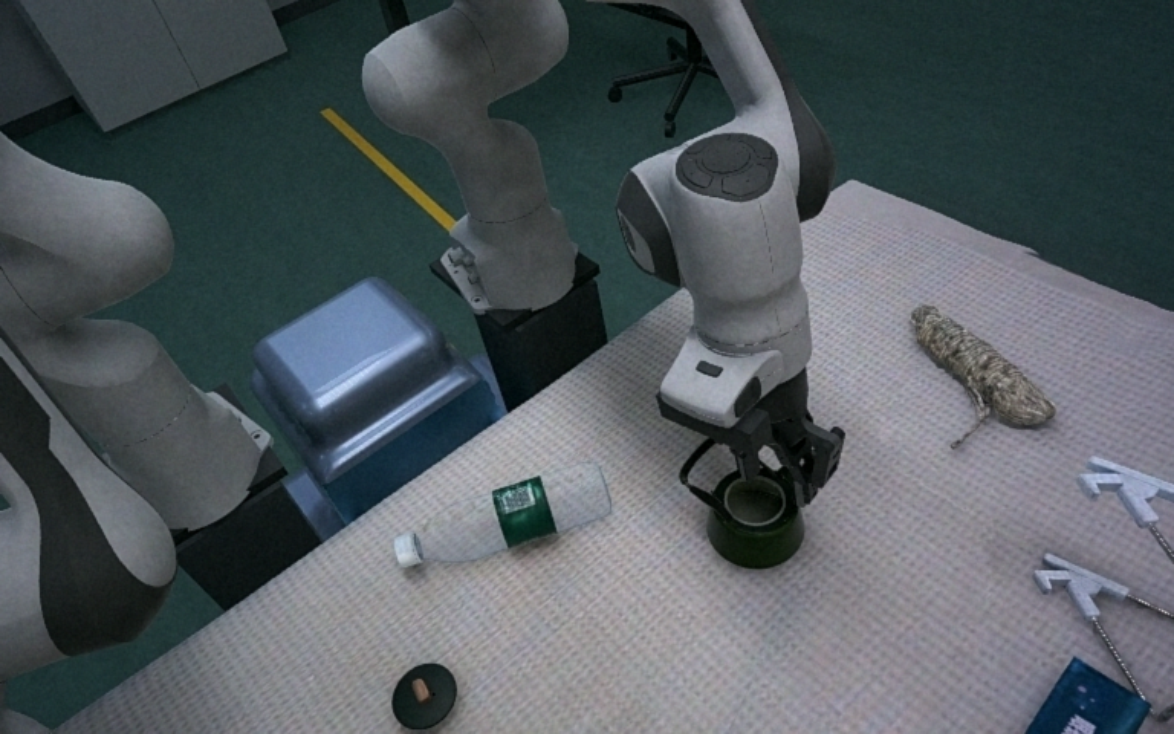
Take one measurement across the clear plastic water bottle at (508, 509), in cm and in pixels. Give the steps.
Real size ≈ 6.2 cm
Opposite edges: (501, 487), (520, 545)
Size in pixels = √((520 - 501)² + (545 - 487)²) = 61 px
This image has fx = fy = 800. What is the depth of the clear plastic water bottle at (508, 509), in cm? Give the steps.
Distance = focal length × real size / size in pixels = 800 × 6.2 / 61 = 81.3 cm
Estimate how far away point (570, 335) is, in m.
1.17
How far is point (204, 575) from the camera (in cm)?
96.4
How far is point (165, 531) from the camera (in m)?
0.50
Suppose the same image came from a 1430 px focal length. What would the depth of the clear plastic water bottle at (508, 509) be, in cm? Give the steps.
Distance = focal length × real size / size in pixels = 1430 × 6.2 / 61 = 145.3 cm
